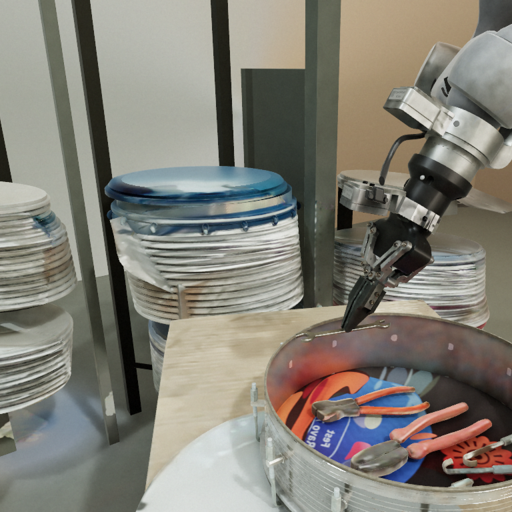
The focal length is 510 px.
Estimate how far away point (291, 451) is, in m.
0.46
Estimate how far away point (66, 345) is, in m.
1.12
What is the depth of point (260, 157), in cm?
130.9
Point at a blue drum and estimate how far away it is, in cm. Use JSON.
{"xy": [157, 215], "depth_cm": 90.2}
